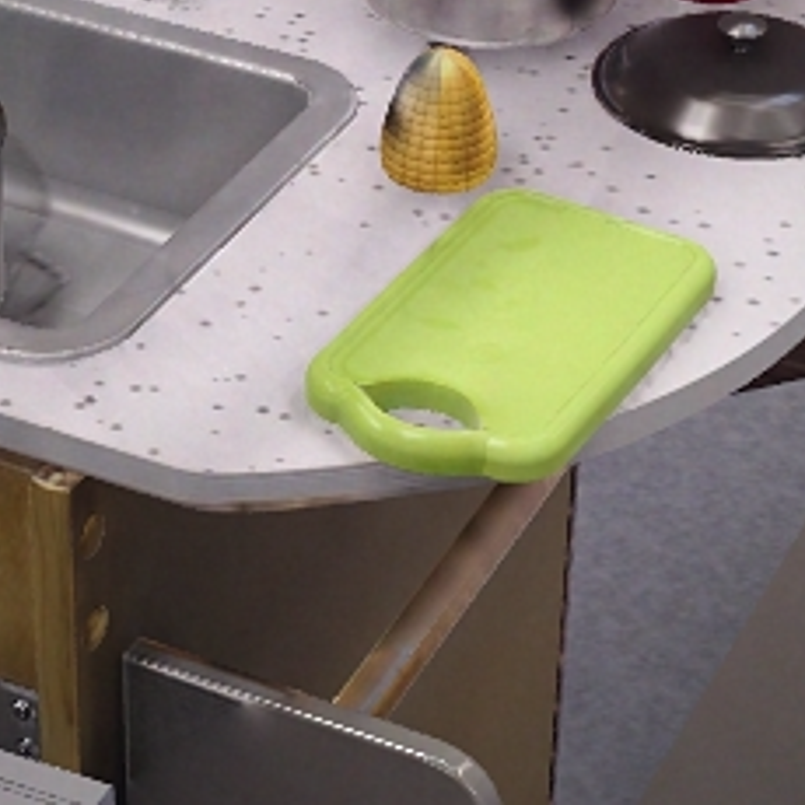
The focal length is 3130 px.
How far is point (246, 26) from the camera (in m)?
1.045
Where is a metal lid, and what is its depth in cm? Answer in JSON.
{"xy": [750, 113], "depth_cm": 97.8}
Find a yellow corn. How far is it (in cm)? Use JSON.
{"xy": [439, 99], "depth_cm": 94.2}
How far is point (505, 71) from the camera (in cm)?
101.9
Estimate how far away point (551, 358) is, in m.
0.861
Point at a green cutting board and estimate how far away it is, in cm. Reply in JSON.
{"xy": [498, 351], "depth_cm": 86.4}
